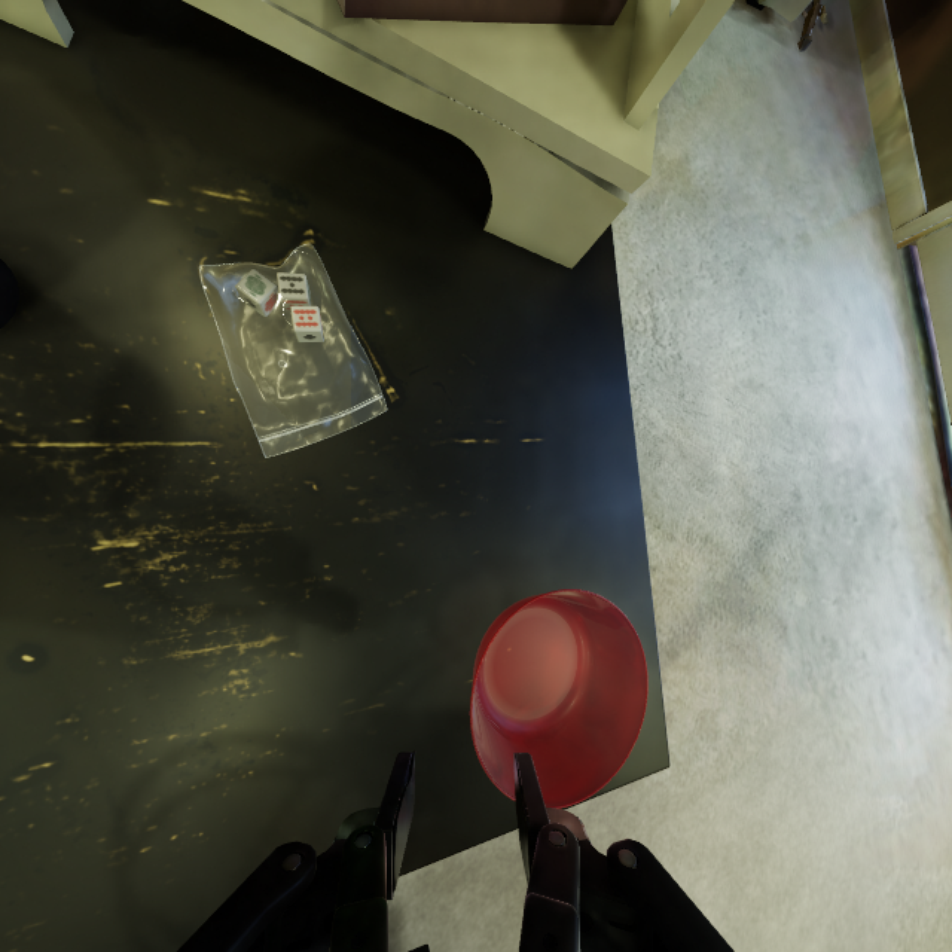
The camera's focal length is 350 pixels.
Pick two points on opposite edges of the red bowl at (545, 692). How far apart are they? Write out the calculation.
True span ≈ 11.1 cm
Edge pixels: (471, 688), (645, 707)
Span in the image = sqrt((645 - 471)^2 + (707 - 688)^2) = 175 px
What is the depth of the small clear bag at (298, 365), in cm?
20.0
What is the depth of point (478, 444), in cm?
25.7
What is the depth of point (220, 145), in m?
0.223
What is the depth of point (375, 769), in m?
0.215
